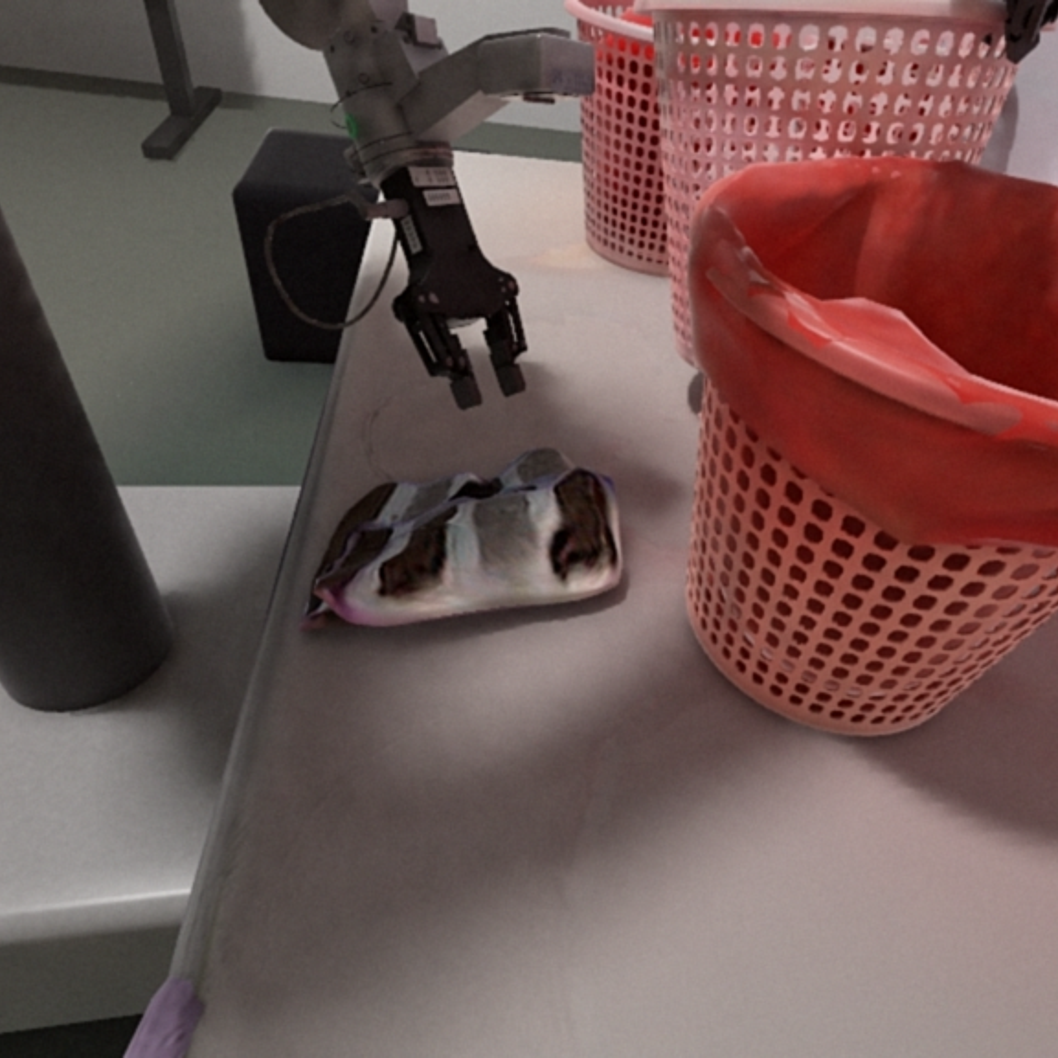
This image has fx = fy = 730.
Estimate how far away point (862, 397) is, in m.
0.273
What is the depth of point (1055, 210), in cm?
44.2
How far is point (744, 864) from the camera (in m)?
0.391
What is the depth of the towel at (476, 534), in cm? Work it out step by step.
Physical span ≈ 20.5 cm
Edges: (323, 555), (618, 515)
Span in the image = √((618 − 323)² + (555 − 515)²) = 298 px
Distance = focal length × physical span ÷ span in the image = 730 × 20.5 ÷ 298 = 50.2 cm
